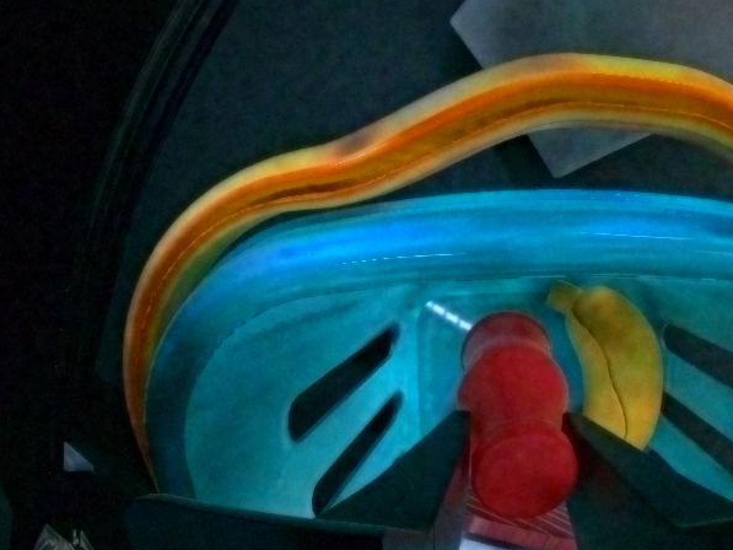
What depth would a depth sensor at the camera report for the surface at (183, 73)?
197mm
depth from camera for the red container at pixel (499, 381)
98mm
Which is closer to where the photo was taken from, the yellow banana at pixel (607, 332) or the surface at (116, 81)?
the yellow banana at pixel (607, 332)
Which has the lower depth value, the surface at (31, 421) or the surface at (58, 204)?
the surface at (58, 204)
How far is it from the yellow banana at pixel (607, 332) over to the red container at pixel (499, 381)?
77mm
